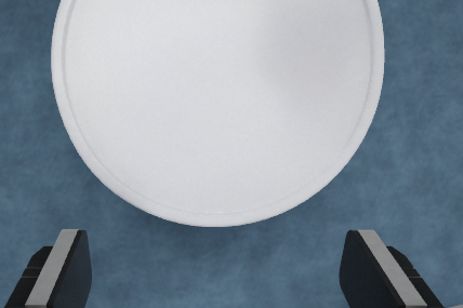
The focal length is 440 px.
[request] how much to nudge the hand left or right for pixel (71, 53)
[centimeters] Round it. Return JSON. Use signs: + is right.
[reply] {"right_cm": -4}
[request] I'm trying to aim at pixel (160, 39) — tell me the sideways and up/down shift. [centimeters] Round it. Return JSON. Positive means right and up.
[reply] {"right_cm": -2, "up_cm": 6}
[request] Pixel (168, 224) on the left side of the tool? Return JSON.
[reply] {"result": true}
[request] How far from the camera would you say pixel (71, 53) is? [centimeters] Round it. Return JSON.
[reply] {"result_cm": 13}
[request] Measured only along the gripper's pointing direction, how far away from the fingertips is pixel (168, 224)? [centimeters] Round it. Return JSON.
[reply] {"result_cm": 6}
[request] Find the distance between pixel (160, 39) and the camera. [centimeters] Round it. Return JSON.
[reply] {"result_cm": 13}
